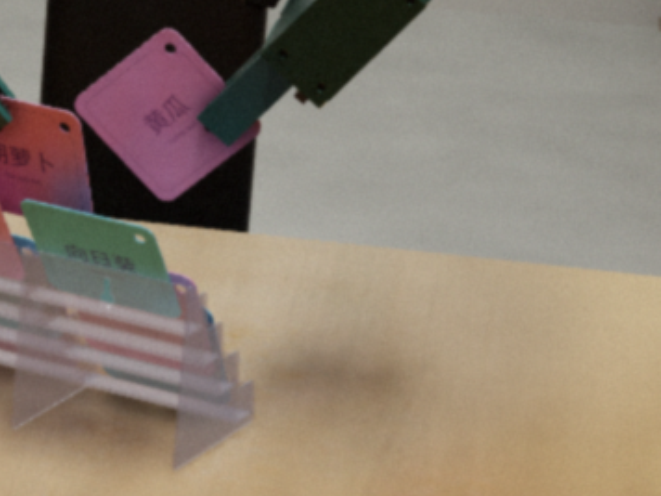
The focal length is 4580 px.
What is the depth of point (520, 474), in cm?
249.0
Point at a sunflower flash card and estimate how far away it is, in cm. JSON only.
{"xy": [51, 229], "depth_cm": 243.6}
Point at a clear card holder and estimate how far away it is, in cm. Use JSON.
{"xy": [136, 346], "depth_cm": 247.9}
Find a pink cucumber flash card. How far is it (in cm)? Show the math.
Location: (177, 84)
Opposite edges: (119, 63), (214, 168)
Span in the image = √((214 - 119)² + (168 - 63)²) = 142 px
Real span ≈ 8.0 cm
Distance from the camera = focal length · real span / span in the image = 4580 · 8.0 / 142 = 258.0 cm
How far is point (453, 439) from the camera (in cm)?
253.4
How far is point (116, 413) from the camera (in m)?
2.535
